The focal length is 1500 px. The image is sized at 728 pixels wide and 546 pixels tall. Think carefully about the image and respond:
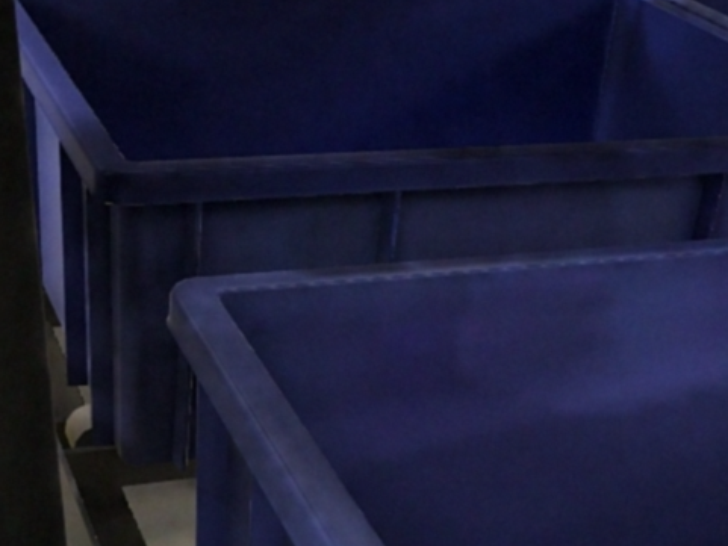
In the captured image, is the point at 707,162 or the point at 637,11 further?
the point at 637,11

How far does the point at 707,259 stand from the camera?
65.3cm

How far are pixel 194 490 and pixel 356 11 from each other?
0.506 m

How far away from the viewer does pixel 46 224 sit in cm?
91.4

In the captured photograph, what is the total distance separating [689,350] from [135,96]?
492 mm

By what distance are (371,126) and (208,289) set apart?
1.786ft

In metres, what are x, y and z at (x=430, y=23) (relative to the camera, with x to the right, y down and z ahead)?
(0.048, -0.181, 1.086)

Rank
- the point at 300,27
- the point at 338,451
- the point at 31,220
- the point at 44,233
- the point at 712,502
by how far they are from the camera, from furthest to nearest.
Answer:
the point at 300,27, the point at 44,233, the point at 712,502, the point at 338,451, the point at 31,220

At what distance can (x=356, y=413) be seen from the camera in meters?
0.616

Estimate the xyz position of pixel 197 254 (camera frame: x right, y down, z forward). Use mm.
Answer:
(-79, -9, 711)

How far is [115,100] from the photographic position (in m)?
1.021

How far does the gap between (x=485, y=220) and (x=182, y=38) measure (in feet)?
1.102

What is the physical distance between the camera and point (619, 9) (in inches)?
44.68

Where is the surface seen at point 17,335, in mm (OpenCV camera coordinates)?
(-84, 15, 364)

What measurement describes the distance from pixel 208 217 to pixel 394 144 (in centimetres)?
41.3

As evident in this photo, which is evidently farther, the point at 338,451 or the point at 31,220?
the point at 338,451

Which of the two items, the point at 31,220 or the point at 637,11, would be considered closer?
the point at 31,220

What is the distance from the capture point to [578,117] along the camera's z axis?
116.3cm

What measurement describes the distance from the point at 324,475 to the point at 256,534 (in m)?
0.060

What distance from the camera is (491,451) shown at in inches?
25.57

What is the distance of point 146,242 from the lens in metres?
0.711

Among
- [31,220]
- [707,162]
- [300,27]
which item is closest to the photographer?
[31,220]

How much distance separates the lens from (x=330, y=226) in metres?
0.744
